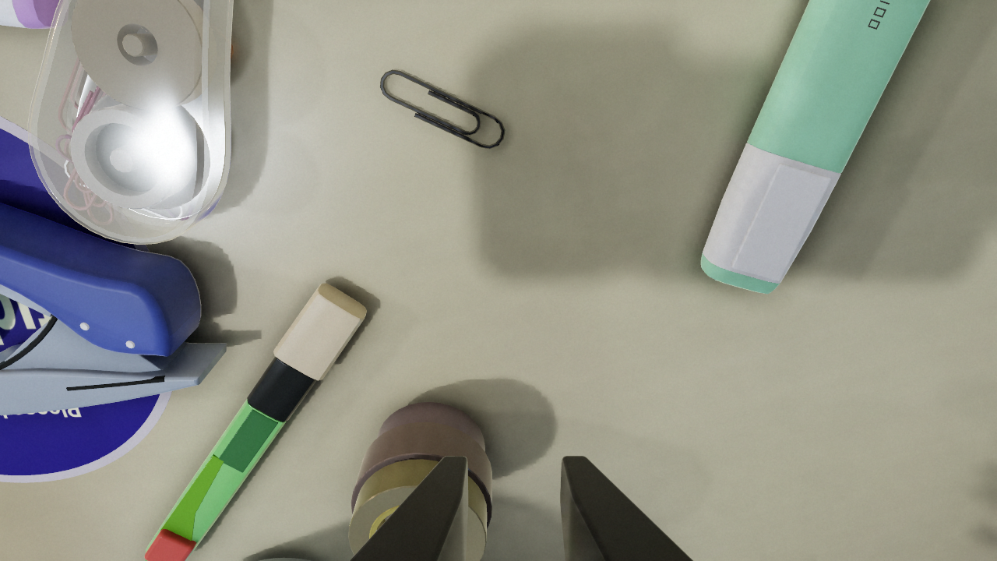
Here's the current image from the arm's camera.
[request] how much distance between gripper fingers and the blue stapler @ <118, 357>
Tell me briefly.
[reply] About 12.4 centimeters from the blue stapler.
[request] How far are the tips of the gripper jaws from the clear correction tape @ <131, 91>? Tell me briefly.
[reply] Close to 12.3 centimeters.
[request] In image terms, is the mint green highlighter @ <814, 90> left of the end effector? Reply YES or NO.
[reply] NO.
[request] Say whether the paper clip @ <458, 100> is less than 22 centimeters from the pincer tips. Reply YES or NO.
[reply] YES.
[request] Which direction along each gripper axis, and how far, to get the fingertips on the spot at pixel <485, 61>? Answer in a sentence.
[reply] It needs 0.6 centimeters left, 7.4 centimeters up and 7.3 centimeters forward.
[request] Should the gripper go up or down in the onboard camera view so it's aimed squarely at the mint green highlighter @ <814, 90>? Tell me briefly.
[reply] Looks like up.
